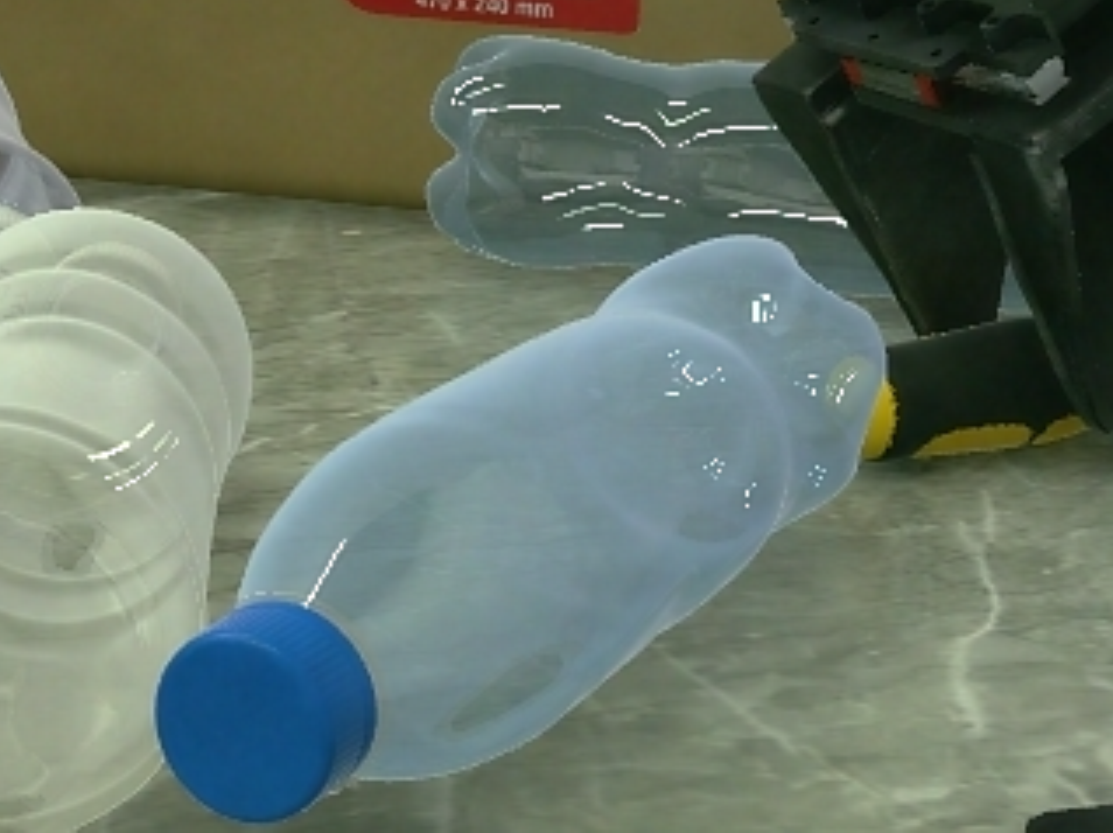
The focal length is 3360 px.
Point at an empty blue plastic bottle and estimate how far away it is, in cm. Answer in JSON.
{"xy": [481, 551], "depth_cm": 51.6}
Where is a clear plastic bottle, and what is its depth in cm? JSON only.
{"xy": [117, 411], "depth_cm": 53.5}
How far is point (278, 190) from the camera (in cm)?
92.3
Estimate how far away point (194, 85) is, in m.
0.920
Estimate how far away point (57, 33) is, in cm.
92.6
